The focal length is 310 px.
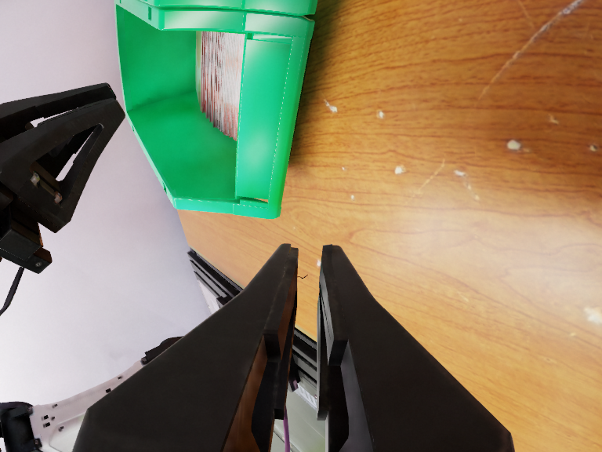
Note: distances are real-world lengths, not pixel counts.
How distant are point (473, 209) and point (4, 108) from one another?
25.4 centimetres

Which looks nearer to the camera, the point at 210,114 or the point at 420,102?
the point at 420,102

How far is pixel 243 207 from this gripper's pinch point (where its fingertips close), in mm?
99

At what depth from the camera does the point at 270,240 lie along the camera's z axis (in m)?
0.281

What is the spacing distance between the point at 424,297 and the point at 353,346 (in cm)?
12.4

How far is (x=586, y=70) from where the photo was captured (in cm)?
6.0

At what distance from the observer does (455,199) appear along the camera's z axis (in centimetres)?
12.2

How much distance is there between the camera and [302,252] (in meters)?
0.243

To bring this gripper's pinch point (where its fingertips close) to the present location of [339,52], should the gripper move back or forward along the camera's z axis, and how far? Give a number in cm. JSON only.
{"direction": "forward", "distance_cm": 3.9}

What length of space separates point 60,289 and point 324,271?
2.211 ft

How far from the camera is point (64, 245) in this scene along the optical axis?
0.502 metres

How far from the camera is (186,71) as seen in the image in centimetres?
25.1

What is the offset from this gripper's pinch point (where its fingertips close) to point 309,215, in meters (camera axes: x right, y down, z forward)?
(0.003, -0.018, 0.116)

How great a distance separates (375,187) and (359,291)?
101 millimetres

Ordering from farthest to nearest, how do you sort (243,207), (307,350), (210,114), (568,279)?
1. (307,350)
2. (210,114)
3. (243,207)
4. (568,279)

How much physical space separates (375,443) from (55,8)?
2.471 feet

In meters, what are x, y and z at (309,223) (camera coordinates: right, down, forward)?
(0.006, -0.002, 0.219)

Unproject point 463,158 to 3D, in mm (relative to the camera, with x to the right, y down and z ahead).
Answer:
(65, -27, 111)

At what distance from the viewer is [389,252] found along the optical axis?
0.546ft

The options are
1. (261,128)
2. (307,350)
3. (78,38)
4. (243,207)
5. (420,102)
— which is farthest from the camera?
(78,38)

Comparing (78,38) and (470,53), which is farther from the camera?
(78,38)

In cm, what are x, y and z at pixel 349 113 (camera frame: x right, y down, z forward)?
(2.5, -5.7, 15.1)

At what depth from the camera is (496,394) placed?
0.132 metres

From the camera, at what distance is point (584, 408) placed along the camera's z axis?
0.087m

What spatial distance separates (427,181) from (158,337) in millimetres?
723

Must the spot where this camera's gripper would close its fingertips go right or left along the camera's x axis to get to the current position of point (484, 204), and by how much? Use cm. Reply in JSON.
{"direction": "right", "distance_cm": 7.1}

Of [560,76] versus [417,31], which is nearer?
[560,76]
